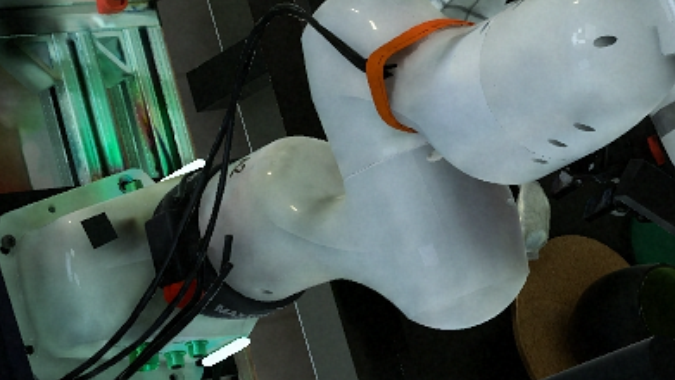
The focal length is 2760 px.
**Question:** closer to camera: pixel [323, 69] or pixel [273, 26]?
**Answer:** Pixel [323, 69]

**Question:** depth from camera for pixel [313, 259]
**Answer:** 2.01 meters

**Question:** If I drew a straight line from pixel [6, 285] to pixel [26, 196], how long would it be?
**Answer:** 0.15 meters

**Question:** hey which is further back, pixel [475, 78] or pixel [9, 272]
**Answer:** Pixel [9, 272]

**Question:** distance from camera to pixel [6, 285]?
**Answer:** 2.02 meters

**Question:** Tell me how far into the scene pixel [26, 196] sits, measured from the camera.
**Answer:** 2.16 meters

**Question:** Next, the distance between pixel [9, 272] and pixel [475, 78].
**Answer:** 0.50 meters

